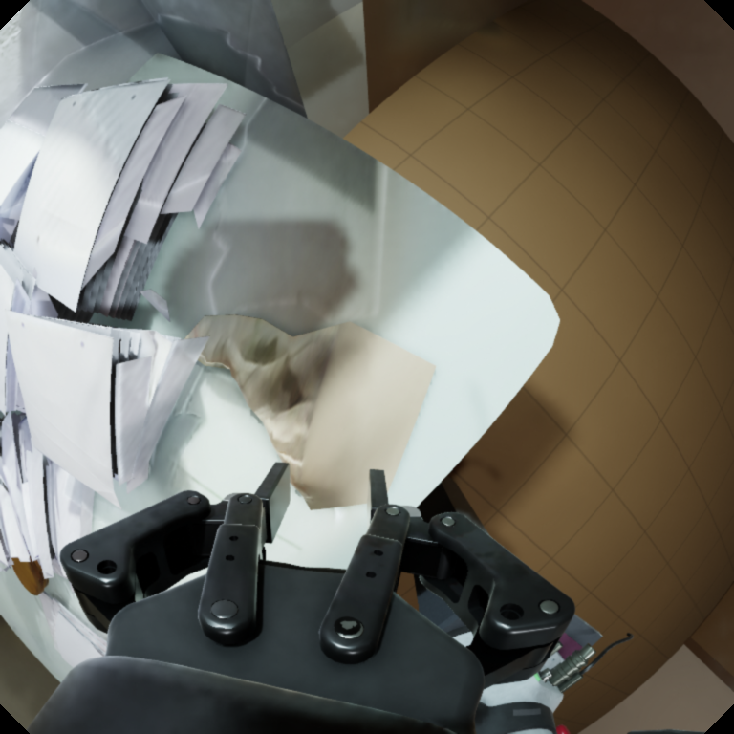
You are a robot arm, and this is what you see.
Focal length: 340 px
Depth estimate for the thin white strips at x=27, y=504, please.
From the viewpoint of this photo, the thin white strips at x=27, y=504 are 26.4 cm away.
Depth reading at the beige sheet at x=319, y=420?
The scene depth at the beige sheet at x=319, y=420 is 30.1 cm.
ok so point x=513, y=510 and point x=393, y=354, which one is further away from the camera in this shot
Of the two, point x=513, y=510 and point x=393, y=354, the farther is point x=513, y=510.
Give me the direct distance from the thin white strips at x=27, y=504 to the beige sheet at x=319, y=420.
The estimated distance from the beige sheet at x=319, y=420 to the thin white strips at x=27, y=504 is 42.5 cm.
How far is point x=170, y=370 from me, looking through this camera?
Looking through the camera, point x=170, y=370 is about 28.3 cm away.
What distance is point x=97, y=555 from the camera at?
The range from the camera to point x=97, y=555 is 6.2 cm.
Distance of point x=617, y=196 from the lens?
Point x=617, y=196 sits 100.5 cm from the camera.
